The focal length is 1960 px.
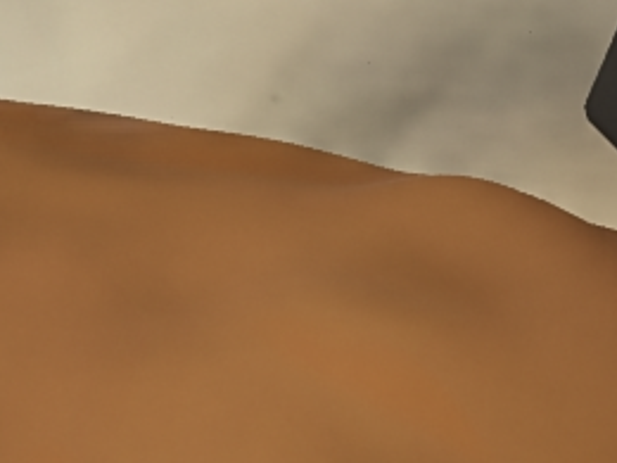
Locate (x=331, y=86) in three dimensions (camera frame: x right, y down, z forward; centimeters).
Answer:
(0.6, -3.6, 48.3)

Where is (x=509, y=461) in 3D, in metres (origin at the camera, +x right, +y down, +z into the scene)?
(0.026, 0.029, 0.250)

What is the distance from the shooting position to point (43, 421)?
0.252 m

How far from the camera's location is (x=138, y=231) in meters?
0.290

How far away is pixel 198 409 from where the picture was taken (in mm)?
251

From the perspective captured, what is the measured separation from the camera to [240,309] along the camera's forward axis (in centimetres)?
26.7

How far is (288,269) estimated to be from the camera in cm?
27.6

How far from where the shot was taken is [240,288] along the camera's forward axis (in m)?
0.274

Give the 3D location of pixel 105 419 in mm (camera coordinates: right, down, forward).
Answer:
(-25, 24, 251)

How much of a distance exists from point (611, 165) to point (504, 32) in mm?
59

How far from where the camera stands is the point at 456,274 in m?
0.278

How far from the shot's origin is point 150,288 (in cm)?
27.8

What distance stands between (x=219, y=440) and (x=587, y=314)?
5.5 centimetres

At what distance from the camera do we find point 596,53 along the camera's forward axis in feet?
1.570
